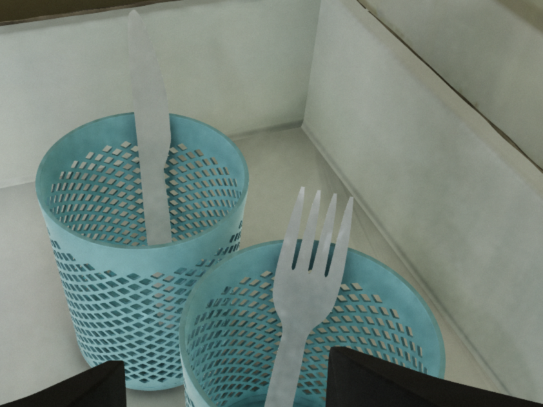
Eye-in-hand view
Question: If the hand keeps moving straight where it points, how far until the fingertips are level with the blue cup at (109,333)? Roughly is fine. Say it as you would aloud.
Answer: seventeen centimetres

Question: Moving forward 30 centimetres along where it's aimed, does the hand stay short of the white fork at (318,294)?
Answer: no

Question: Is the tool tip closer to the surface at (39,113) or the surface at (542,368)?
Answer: the surface at (542,368)

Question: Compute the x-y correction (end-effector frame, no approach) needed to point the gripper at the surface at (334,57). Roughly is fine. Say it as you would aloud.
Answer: right: eight centimetres, up: three centimetres

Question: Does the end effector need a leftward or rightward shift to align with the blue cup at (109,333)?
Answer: left

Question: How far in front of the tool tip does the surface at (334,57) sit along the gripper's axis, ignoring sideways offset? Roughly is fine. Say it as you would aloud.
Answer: thirty-five centimetres

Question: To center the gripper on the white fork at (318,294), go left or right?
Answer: right

